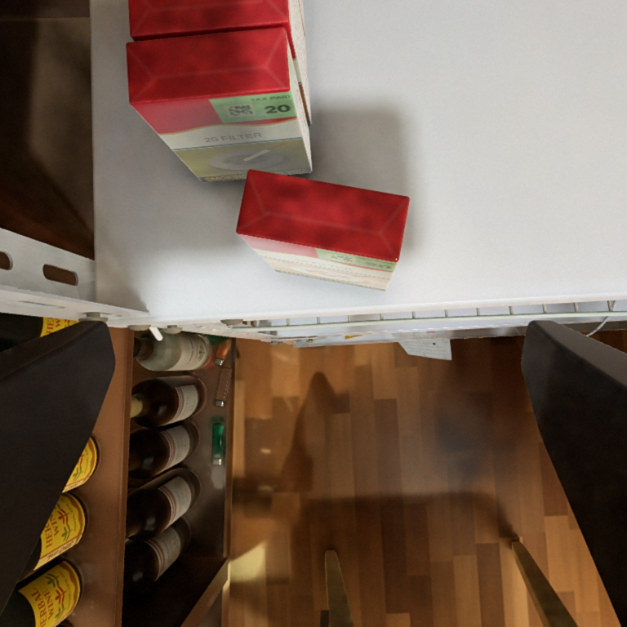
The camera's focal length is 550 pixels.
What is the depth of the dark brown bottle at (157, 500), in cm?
94.8
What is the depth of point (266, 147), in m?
0.237
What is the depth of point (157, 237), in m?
0.274
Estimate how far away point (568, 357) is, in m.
0.085
